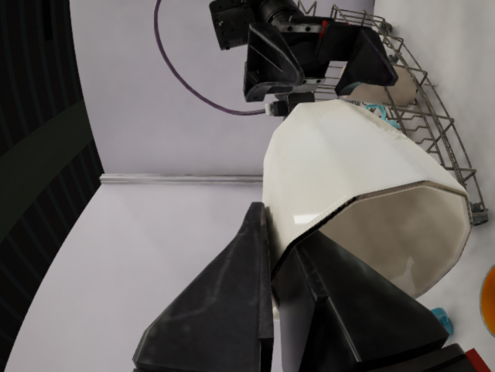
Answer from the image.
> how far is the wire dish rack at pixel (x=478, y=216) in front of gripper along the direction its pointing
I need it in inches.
4.8
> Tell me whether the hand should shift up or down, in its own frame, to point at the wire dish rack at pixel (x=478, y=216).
down
